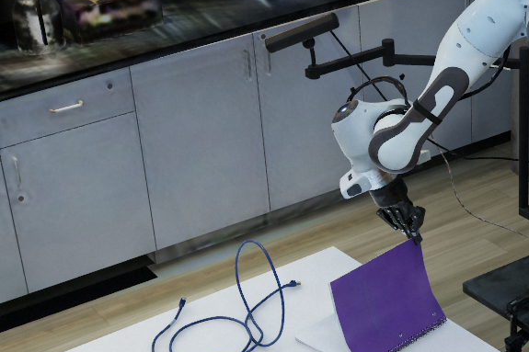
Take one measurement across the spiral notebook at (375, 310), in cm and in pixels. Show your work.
Real size ~ 29.6 cm
Edges: (311, 347), (428, 280)
Apparent size = sqrt((428 - 311)**2 + (347 - 280)**2) = 135 px
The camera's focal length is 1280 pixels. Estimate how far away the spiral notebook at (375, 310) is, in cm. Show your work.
Distance = focal length * real size / apparent size = 1280 * 29.6 / 135 = 280.7 cm
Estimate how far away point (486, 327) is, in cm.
409.6
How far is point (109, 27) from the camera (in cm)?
422.0
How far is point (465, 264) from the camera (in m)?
4.462
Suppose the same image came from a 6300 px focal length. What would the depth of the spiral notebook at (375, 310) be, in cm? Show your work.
Distance = focal length * real size / apparent size = 6300 * 29.6 / 135 = 1381.3 cm
